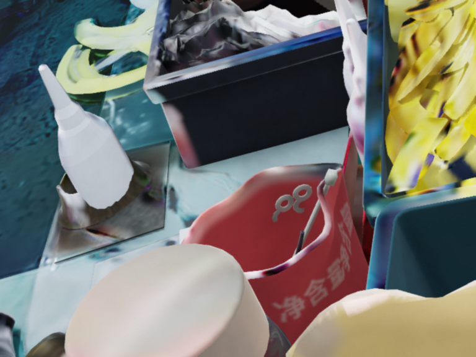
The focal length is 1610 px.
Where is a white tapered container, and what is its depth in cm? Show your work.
Location: (97, 168)
Endpoints: (65, 171), (118, 140)
Span in the image = sqrt((118 - 65)**2 + (171 - 140)**2) = 61 px
Physical span ~ 3.5 cm
Depth = focal length * physical span / span in the image = 1610 * 3.5 / 61 = 92.4 cm
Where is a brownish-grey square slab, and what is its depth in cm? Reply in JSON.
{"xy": [119, 220], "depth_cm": 87.9}
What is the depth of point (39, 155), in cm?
96.7
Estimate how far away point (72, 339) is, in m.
0.53
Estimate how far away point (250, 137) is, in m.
0.88
